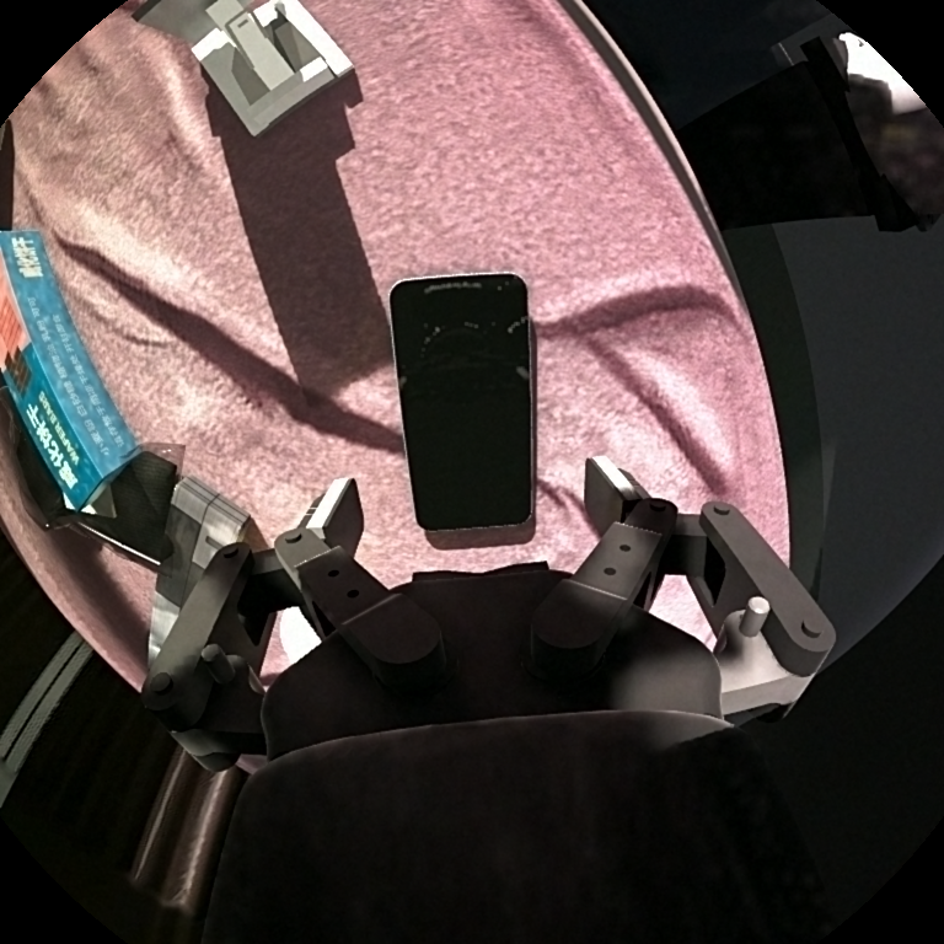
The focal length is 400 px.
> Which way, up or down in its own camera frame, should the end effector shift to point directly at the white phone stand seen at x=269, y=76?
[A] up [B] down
[A] up
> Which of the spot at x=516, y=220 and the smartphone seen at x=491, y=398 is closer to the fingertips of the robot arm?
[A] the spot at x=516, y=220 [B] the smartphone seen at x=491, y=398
[B] the smartphone seen at x=491, y=398
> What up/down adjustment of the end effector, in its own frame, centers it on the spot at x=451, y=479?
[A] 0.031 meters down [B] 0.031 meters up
[A] 0.031 meters down
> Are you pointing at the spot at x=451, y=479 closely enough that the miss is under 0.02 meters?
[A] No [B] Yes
[A] No
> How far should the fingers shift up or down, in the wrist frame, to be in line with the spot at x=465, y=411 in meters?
0.010 meters up.
